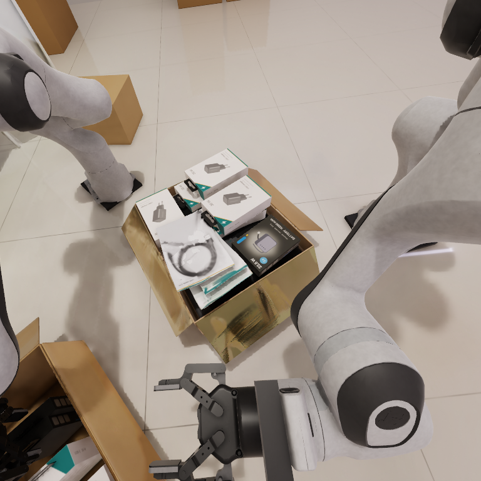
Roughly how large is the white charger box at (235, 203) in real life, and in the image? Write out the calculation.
True span ≈ 16.7 cm
Edge pixels: (207, 222), (261, 187)
Span in pixels = sqrt((261 - 207)^2 + (222 - 187)^2) = 64 px
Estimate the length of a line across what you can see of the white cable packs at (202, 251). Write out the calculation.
True span ≈ 14.6 cm
Edge pixels: (170, 275), (221, 238)
Span in pixels = sqrt((221 - 170)^2 + (275 - 238)^2) = 63 px
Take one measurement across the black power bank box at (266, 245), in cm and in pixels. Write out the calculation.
True span ≈ 10.2 cm
Edge pixels: (252, 227), (279, 260)
Span in pixels = sqrt((279 - 252)^2 + (260 - 227)^2) = 43 px
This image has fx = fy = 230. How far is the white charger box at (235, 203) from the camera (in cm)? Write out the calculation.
Depth = focal length * true span / span in pixels = 230 * 16.7 / 64 = 60.0 cm
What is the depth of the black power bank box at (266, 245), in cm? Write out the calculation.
Depth = focal length * true span / span in pixels = 230 * 10.2 / 43 = 54.6 cm
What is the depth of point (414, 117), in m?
0.472
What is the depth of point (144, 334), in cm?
66.1
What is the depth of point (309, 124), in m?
1.064
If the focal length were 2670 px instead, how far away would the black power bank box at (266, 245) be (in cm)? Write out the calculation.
Depth = focal length * true span / span in pixels = 2670 * 10.2 / 43 = 633.3 cm
